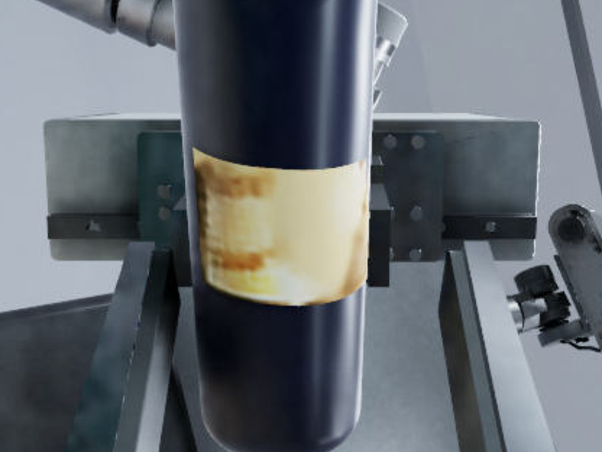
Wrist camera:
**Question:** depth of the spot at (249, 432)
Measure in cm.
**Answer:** 11.8 centimetres

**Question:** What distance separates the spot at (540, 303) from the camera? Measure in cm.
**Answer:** 71.3 centimetres

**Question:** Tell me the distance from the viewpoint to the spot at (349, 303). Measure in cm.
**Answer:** 11.3 centimetres

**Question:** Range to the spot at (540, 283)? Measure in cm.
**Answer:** 72.4 centimetres

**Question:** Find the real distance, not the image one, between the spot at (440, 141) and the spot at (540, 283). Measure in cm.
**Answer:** 55.0 centimetres

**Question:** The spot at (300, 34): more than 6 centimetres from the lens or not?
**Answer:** Yes

